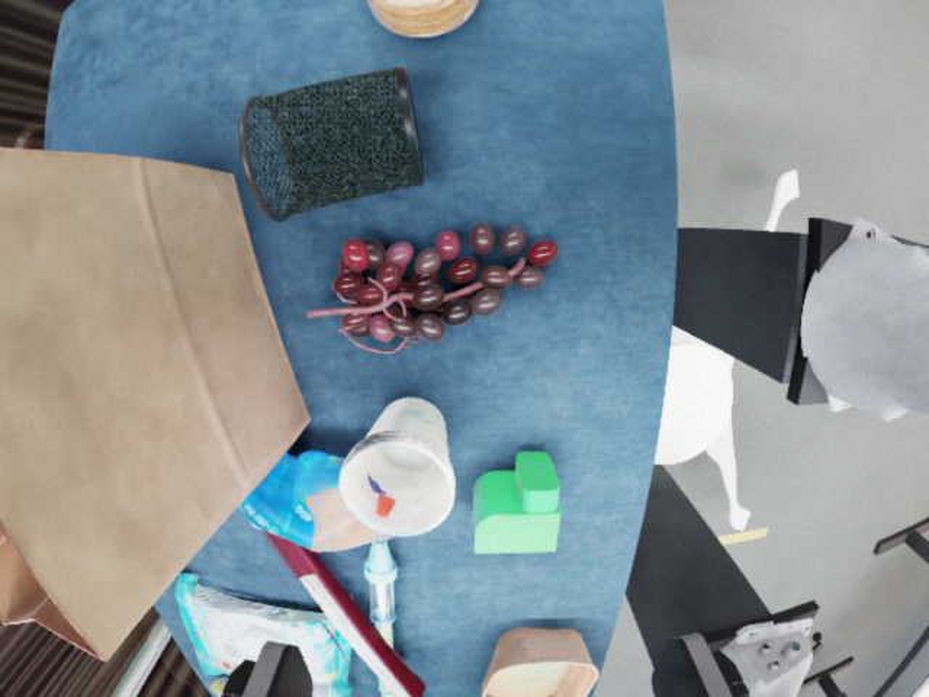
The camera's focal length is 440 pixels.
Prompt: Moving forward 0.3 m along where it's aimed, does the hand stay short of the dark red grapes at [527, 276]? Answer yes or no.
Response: no

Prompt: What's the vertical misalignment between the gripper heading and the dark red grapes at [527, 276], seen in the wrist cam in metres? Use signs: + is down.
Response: -0.060

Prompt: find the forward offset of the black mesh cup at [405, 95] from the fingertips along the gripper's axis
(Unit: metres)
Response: 0.176

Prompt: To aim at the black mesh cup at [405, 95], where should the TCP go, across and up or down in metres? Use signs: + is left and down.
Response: 0.037, -0.169

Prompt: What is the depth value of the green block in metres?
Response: 0.317

